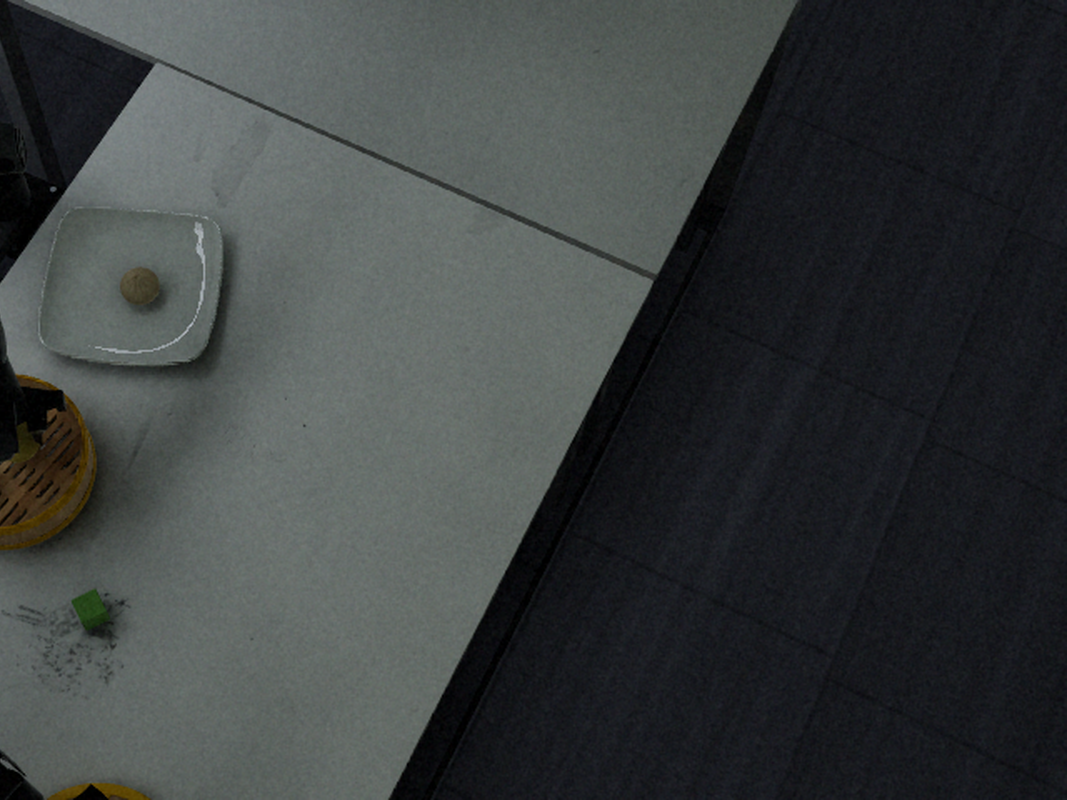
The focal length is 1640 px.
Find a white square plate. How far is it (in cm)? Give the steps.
Position in the image: (190, 250)
Opposite edges: (45, 277), (219, 296)
Span in the image = √((219 − 45)² + (296 − 277)²) = 175 px
Physical span ≈ 23.6 cm
Depth = focal length × physical span / span in the image = 1640 × 23.6 / 175 = 221.2 cm
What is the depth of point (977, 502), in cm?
293.3
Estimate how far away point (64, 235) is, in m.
2.23
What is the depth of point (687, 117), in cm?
236.6
